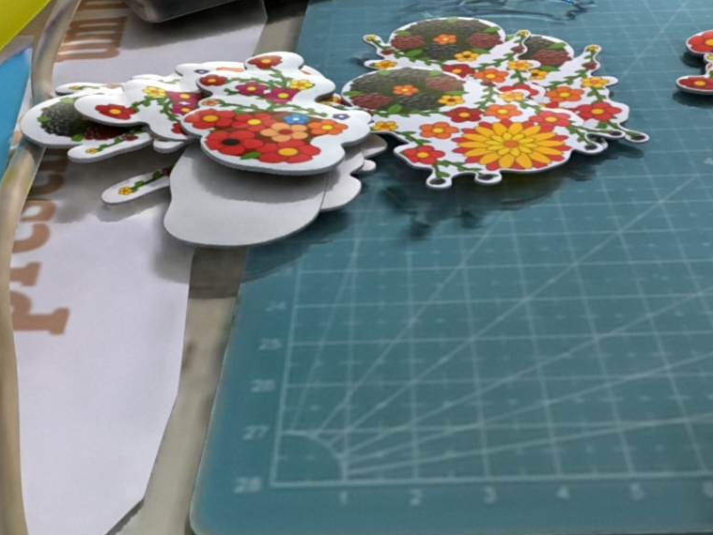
Q: Estimate the distance from the camera to the floral cutout at (509, 139). A rough figure will do. Spell it out.
A: twenty centimetres
Q: Estimate the distance from the camera to point (25, 179). A rough figure will do. Spell it out.
A: eighteen centimetres
Q: Estimate the distance from the camera to point (499, 409). A rough figure will do. Spell it out.
A: fourteen centimetres
Q: Estimate the distance from the camera to point (124, 423). A rough figure will do. Spell it out.
A: fourteen centimetres
Q: Estimate the distance from the camera to point (514, 52). A rough figure will do. Spell it out.
A: twenty-four centimetres
